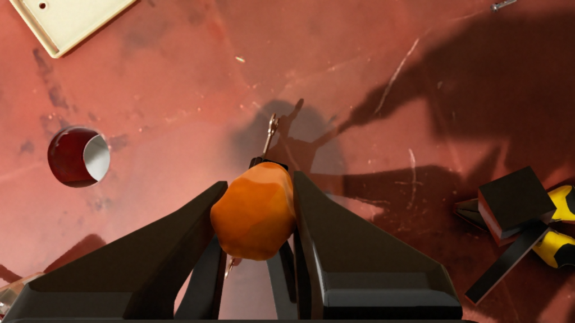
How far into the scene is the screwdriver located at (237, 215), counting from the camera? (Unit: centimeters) 10.1 centimeters
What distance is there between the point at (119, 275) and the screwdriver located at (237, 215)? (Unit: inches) 1.3 inches
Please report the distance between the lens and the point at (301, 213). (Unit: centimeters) 9.8 centimeters
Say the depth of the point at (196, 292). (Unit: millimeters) 121 millimeters
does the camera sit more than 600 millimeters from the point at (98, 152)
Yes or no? yes
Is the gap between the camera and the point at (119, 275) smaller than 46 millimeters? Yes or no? no
